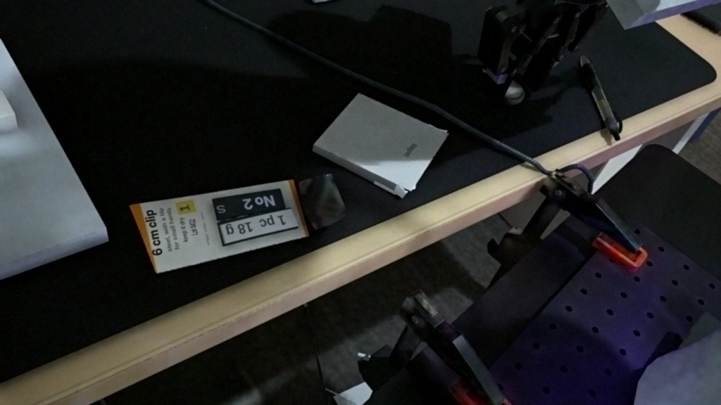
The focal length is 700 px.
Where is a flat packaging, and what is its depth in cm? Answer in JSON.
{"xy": [264, 223], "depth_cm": 51.3}
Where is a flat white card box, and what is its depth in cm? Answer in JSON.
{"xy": [399, 166], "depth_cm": 57.8}
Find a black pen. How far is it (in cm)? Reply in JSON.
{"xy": [596, 91], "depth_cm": 71.3}
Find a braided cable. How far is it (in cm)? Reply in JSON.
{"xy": [316, 57], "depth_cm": 66.0}
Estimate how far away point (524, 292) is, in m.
0.57
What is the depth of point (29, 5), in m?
0.63
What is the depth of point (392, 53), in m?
0.70
